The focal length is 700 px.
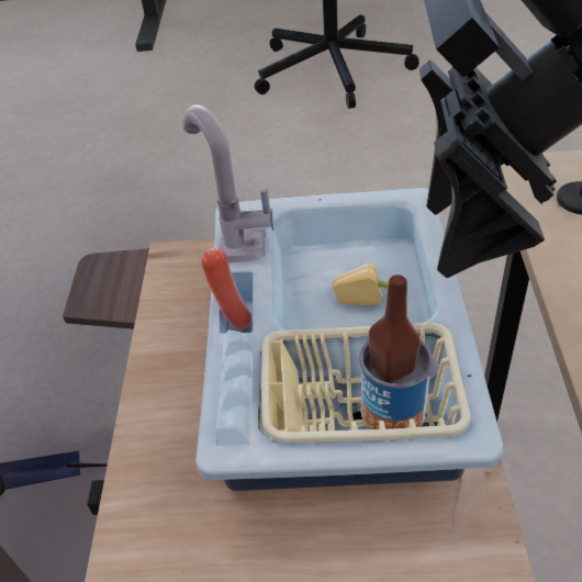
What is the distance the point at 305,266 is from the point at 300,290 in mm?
46

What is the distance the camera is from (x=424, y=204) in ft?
2.808

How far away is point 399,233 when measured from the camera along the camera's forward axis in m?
0.888

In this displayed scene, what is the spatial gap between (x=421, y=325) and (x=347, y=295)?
0.129 meters

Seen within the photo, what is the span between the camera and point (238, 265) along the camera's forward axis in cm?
80.0

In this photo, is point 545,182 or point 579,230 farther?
point 579,230

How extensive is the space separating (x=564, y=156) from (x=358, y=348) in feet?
1.930

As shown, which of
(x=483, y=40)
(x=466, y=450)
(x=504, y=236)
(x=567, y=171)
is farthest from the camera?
(x=567, y=171)

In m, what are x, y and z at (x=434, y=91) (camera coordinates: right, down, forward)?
(0.104, -0.145, 0.515)

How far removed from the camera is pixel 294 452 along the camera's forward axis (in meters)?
0.613

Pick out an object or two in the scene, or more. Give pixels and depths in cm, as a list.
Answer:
- yellow dish rack (282,396): 67.3 cm
- yellow bell pepper (366,290): 79.6 cm
- red sausage (214,269): 70.0 cm
- brown sauce bottle (389,331): 59.3 cm
- grey faucet spout (227,190): 75.4 cm

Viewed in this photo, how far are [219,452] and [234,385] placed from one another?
63mm

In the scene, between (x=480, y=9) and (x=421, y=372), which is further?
(x=421, y=372)

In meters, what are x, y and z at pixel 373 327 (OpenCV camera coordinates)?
(0.072, 0.032, 0.609)

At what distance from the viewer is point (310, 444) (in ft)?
2.029

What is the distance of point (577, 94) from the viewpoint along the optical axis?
0.439m

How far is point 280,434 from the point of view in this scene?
61.6cm

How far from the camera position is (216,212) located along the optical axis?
2.875ft
